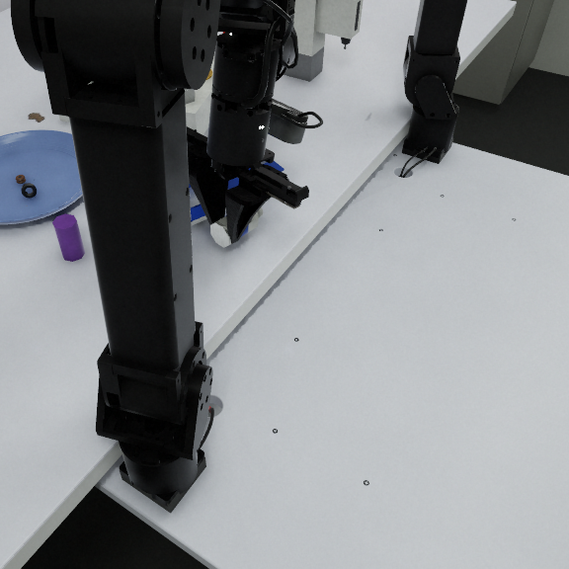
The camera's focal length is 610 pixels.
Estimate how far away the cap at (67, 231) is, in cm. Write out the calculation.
True size ≈ 5.3 cm
Edges: (62, 214), (76, 260)
Size in the image = √((76 - 62)² + (260 - 214)²) = 48 px
Distance from the camera = focal length × true size / size in the image = 610 × 5.3 / 48 = 67.4 cm
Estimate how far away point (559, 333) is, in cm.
63.4
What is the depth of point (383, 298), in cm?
67.9
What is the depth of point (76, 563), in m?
1.234
